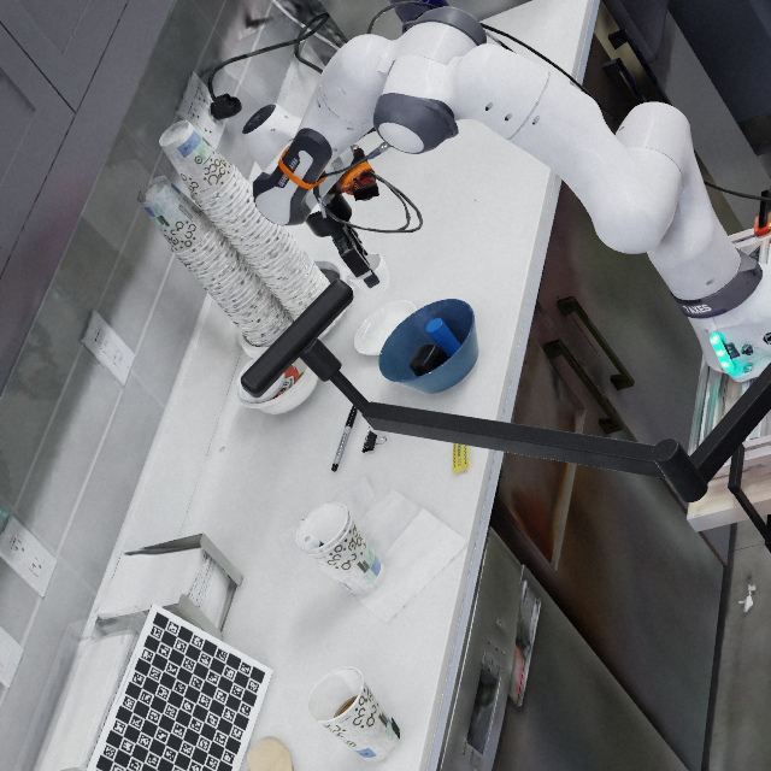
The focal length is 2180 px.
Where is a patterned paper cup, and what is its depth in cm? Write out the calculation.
Location: (339, 708)
Opposite edges: (320, 680), (392, 751)
Apparent size = sqrt((392 - 320)^2 + (751 - 680)^2) = 101 px
Actual size ≈ 13.5 cm
Distance from the camera = focal length * actual size / apparent size = 2180 * 13.5 / 101 = 291.4 cm
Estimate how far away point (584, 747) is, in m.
3.256
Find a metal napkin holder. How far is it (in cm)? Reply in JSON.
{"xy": [223, 561], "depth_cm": 333.1}
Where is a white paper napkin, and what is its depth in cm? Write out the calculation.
Location: (427, 536)
Opposite edges: (371, 609), (445, 524)
Apparent size = sqrt((445 - 371)^2 + (609 - 524)^2) = 113 px
Actual size ≈ 16.5 cm
Distance from the camera = focal length * actual size / apparent size = 2180 * 16.5 / 113 = 318.3 cm
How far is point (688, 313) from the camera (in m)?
3.130
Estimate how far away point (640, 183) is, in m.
2.939
